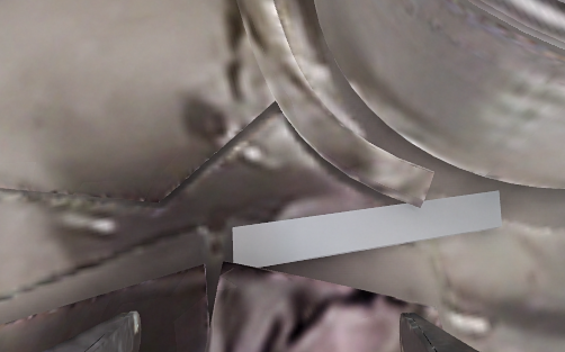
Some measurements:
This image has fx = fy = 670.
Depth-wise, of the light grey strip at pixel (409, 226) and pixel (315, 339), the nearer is pixel (315, 339).
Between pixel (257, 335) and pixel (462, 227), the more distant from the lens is pixel (462, 227).
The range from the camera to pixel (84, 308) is 18.8 cm.
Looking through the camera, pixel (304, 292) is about 18.0 cm away.
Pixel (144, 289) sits 18.9 cm from the camera.
